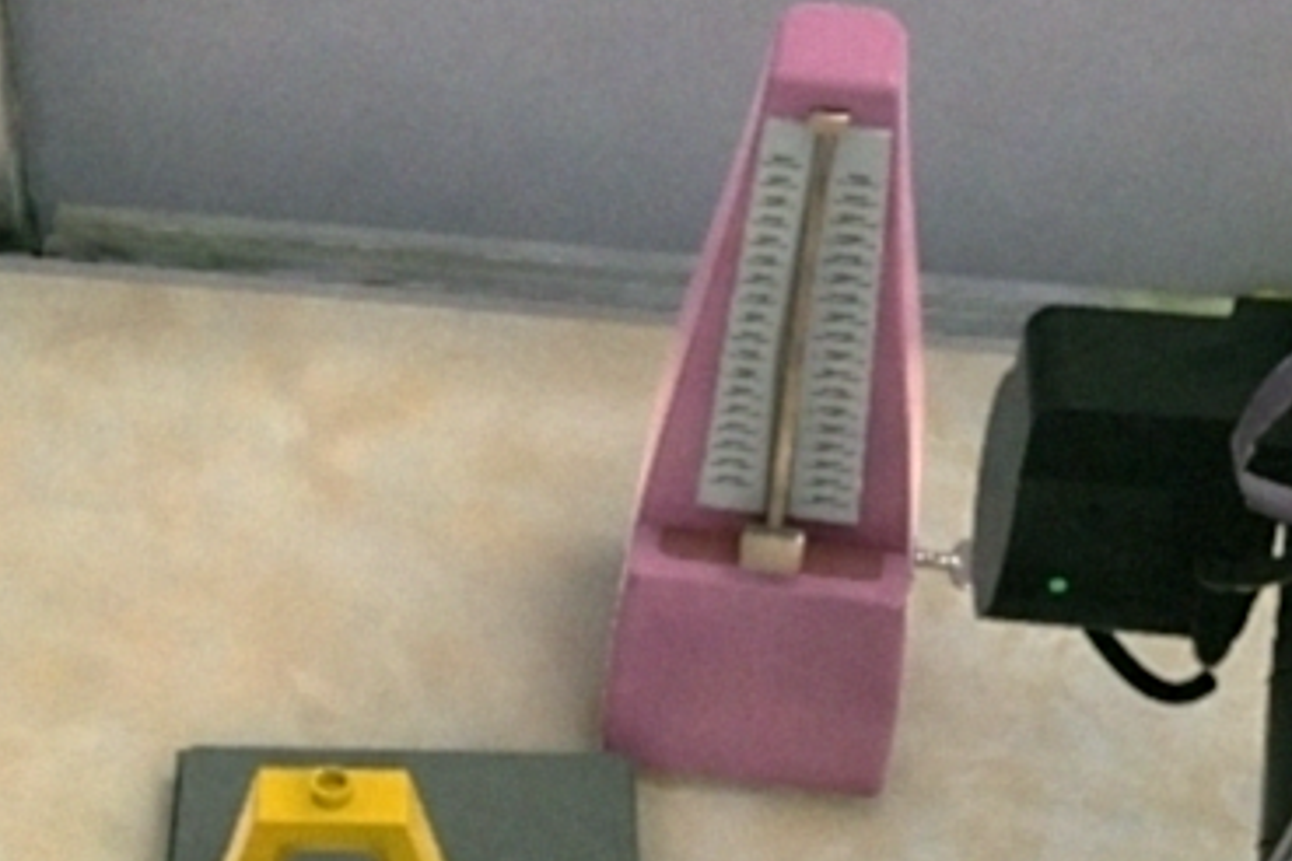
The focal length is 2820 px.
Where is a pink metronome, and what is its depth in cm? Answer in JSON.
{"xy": [765, 509], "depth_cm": 75.3}
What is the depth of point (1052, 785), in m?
0.791
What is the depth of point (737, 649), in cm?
76.2
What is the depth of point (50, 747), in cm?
79.9
